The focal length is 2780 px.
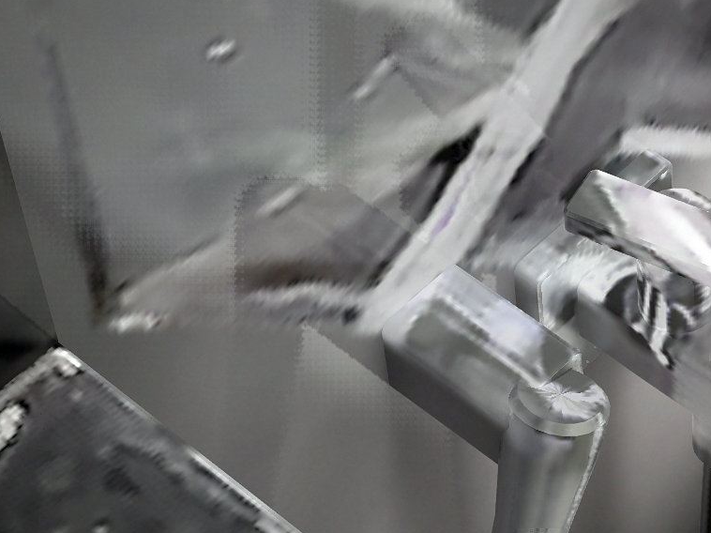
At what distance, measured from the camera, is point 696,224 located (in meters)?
0.660

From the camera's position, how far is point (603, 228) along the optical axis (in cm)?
66.3

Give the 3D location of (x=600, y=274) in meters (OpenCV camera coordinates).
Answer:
(0.062, 0.002, 0.700)

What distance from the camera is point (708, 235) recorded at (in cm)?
65.8

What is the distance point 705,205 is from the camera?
66.9 cm

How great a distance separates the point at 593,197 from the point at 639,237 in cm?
1.7

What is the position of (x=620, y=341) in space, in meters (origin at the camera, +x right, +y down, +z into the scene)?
(0.067, 0.019, 0.701)

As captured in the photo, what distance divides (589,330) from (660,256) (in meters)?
0.056

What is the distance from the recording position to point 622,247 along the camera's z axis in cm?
66.4

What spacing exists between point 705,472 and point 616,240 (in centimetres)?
9.1

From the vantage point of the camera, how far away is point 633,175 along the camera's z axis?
2.299 feet

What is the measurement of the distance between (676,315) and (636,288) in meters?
0.019

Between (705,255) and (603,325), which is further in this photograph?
(603,325)

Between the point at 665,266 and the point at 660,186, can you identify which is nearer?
the point at 665,266

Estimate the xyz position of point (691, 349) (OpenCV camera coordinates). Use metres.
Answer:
(0.083, 0.020, 0.683)

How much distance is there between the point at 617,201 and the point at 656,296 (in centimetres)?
2.7

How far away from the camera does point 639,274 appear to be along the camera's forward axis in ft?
2.228

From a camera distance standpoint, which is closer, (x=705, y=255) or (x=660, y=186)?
(x=705, y=255)

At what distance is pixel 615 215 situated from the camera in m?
0.664

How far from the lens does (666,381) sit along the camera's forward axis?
27.42 inches

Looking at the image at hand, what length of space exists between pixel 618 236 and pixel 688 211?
0.058ft
